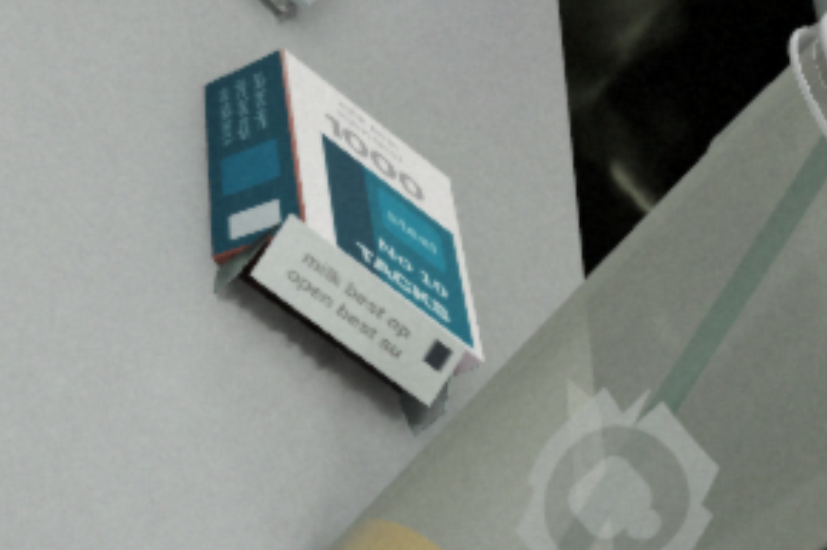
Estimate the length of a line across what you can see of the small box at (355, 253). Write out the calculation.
True size ≈ 9.1 cm
Endpoints: (205, 135), (481, 352)
Size in pixels = √((481 − 205)² + (352 − 135)²) = 351 px
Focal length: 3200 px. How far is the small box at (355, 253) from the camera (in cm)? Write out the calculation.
Depth = focal length × true size / size in pixels = 3200 × 9.1 / 351 = 83.0 cm
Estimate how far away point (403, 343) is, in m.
0.79
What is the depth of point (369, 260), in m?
0.79
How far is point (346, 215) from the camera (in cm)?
80.3
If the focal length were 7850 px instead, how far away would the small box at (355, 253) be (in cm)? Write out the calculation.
Depth = focal length × true size / size in pixels = 7850 × 9.1 / 351 = 203.5 cm
